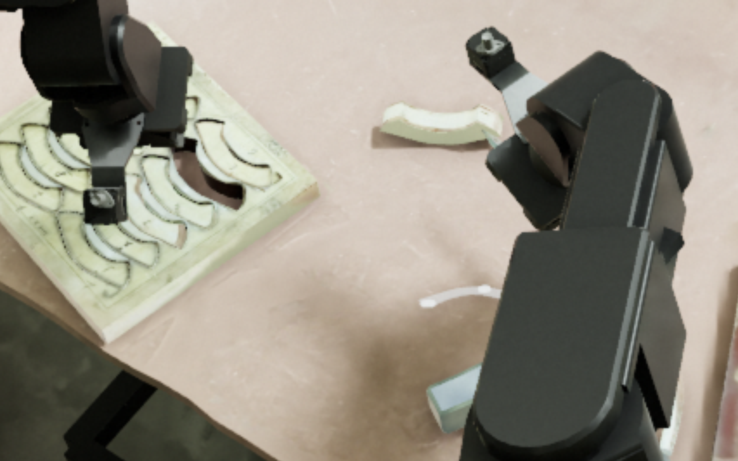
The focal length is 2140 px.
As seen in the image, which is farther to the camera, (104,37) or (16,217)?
(16,217)

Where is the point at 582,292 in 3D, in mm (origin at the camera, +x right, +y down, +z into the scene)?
(120, 34, 1206)

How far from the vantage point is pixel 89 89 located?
4.933ft

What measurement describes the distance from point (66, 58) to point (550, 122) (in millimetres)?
334

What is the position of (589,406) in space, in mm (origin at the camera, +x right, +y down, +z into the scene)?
(117, 93, 1144)

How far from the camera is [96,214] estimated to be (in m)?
1.52

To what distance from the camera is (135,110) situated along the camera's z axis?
4.971 ft

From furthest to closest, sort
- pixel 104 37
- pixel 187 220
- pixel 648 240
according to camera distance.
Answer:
1. pixel 187 220
2. pixel 104 37
3. pixel 648 240

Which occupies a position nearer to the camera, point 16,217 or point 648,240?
point 648,240

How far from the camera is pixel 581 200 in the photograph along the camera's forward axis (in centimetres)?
129.4

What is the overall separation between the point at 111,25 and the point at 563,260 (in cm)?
40.1

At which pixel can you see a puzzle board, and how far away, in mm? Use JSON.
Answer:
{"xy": [139, 278], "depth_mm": 1663}

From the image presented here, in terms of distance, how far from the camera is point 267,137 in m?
1.73

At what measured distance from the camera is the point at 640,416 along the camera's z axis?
45.51 inches

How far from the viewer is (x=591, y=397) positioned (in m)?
1.15

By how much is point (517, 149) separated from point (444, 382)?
0.19 m

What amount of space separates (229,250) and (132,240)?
7.8 cm

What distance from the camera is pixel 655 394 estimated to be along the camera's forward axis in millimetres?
1218
